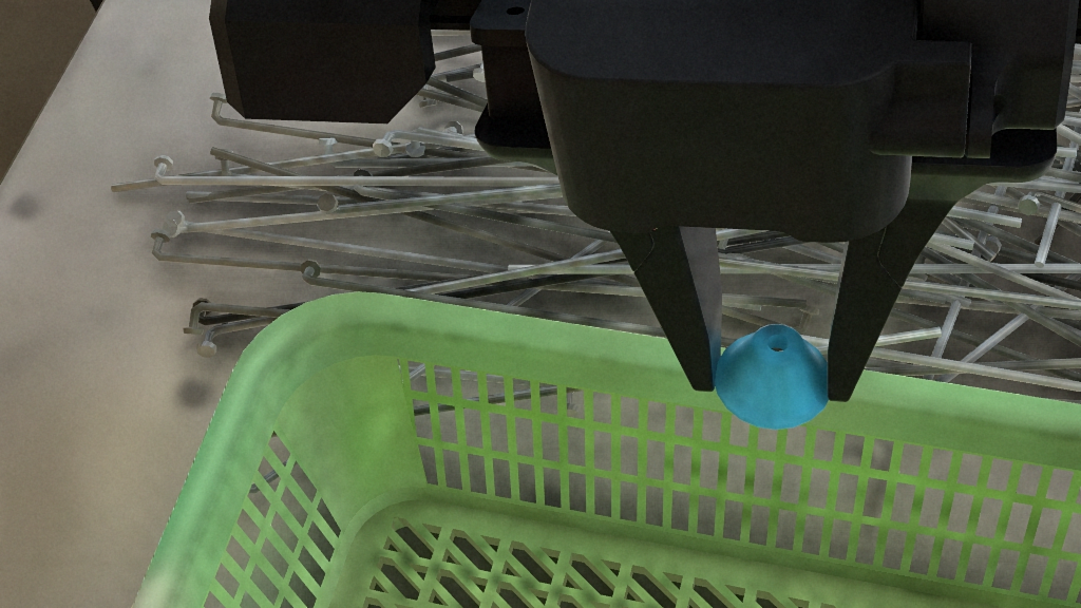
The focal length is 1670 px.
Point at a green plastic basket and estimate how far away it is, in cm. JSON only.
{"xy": [302, 386], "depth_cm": 40.9}
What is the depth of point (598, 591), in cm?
43.4
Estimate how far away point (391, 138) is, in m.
0.47
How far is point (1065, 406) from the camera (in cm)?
37.4
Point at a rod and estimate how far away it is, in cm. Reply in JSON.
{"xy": [326, 206], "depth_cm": 45.6}
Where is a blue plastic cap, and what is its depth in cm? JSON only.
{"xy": [745, 386], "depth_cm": 32.3}
